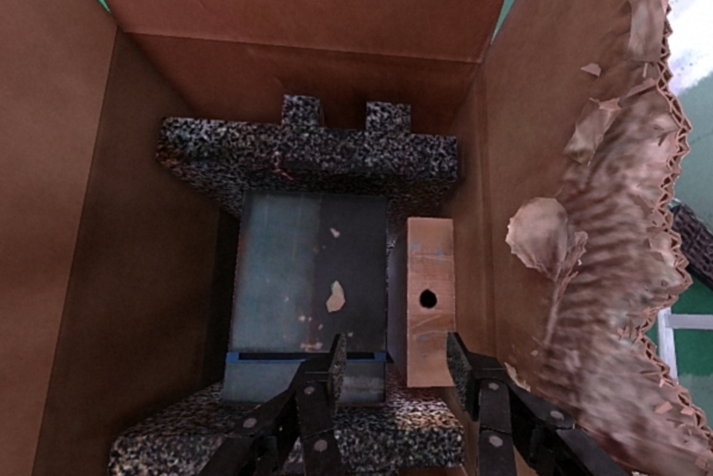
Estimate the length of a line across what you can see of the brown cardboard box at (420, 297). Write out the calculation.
Physical span ≈ 17.8 cm
Edges: (420, 217), (420, 386)
Span in the image = 386 − 217 = 169 px
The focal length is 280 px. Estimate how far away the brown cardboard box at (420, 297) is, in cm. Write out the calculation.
Distance from the camera = focal length × physical span ÷ span in the image = 280 × 17.8 ÷ 169 = 29.5 cm
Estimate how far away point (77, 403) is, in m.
0.194
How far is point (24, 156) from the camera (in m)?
0.160
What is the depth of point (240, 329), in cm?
30.0
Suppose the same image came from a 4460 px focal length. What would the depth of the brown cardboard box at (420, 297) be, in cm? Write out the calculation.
Distance from the camera = focal length × physical span ÷ span in the image = 4460 × 17.8 ÷ 169 = 469.8 cm
